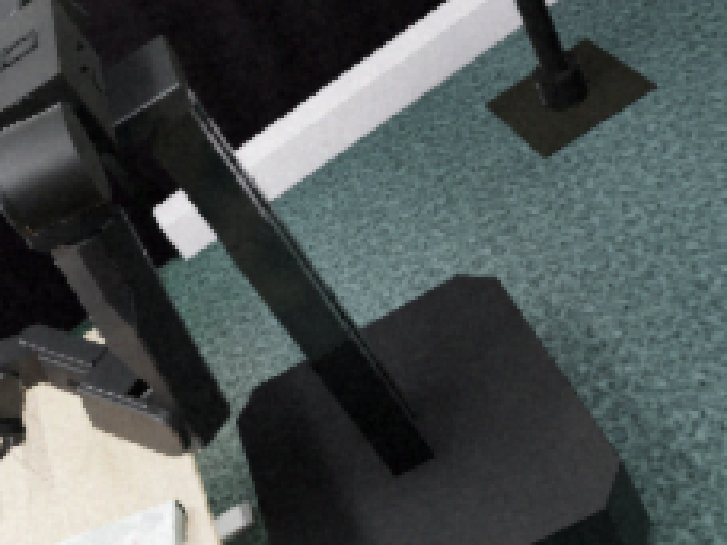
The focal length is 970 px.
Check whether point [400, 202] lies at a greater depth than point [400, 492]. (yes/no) yes
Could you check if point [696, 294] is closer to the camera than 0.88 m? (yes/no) no
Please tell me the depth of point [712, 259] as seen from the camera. Roughly 2.12 m.
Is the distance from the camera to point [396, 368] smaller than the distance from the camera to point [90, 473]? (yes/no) no
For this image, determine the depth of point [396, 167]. Point [396, 167] sits about 2.74 m away.
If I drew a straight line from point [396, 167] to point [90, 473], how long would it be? Approximately 1.48 m.
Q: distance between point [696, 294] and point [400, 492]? Close to 0.77 m.
